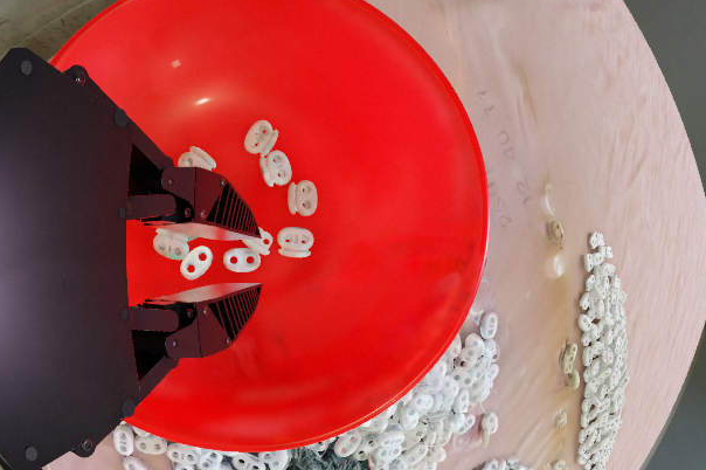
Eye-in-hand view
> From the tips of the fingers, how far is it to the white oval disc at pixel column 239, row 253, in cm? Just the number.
2.0
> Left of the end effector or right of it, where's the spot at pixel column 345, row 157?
right
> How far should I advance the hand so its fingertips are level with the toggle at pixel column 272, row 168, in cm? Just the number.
2.8
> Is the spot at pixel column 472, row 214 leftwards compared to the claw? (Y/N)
N
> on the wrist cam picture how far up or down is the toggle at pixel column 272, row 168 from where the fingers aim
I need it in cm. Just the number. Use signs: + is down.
-5.8
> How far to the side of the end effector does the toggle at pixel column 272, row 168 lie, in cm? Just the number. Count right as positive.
0.5
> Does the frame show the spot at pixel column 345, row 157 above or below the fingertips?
above
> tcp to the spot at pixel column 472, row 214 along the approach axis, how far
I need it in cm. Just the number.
2.4
